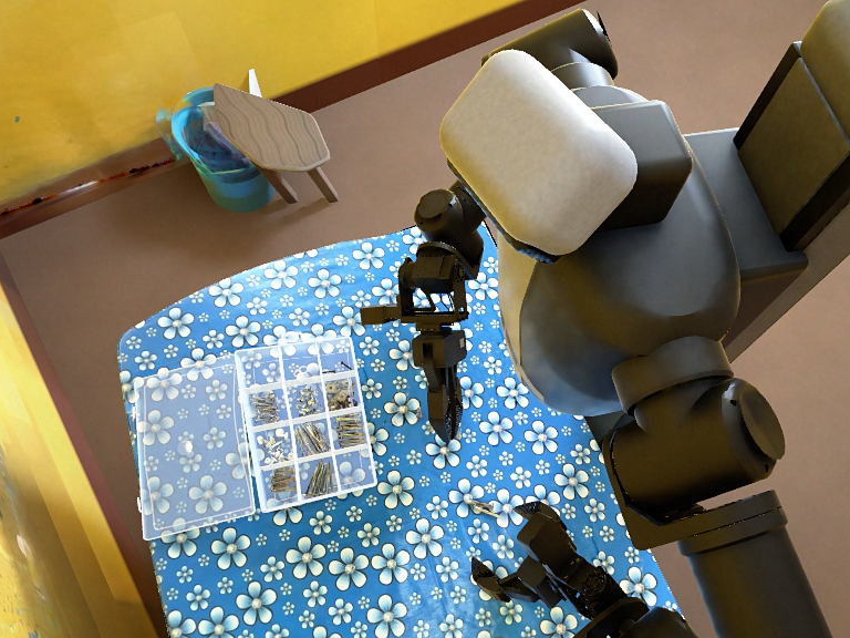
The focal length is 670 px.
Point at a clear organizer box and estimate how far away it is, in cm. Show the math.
Pixel: (187, 482)
Endpoints: (138, 458), (363, 405)
Span in the image = √((363 − 138)² + (458 − 405)²) = 231 px
True span ≈ 36.6 cm
Depth = focal length × true span ÷ span in the image = 670 × 36.6 ÷ 231 = 106.2 cm
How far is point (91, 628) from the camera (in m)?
1.21
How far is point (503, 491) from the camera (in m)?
1.13
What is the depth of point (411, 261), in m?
1.03
